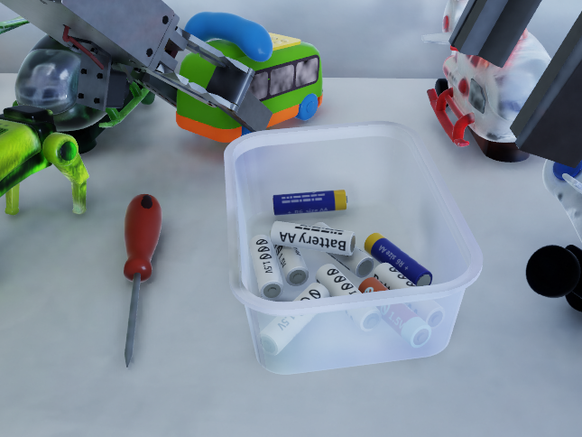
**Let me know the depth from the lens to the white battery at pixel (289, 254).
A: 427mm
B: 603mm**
A

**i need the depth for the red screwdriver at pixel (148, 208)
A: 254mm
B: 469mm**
B

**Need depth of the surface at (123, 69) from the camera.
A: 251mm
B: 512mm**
B

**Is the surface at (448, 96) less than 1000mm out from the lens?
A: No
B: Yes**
B

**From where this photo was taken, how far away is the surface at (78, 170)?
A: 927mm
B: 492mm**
B

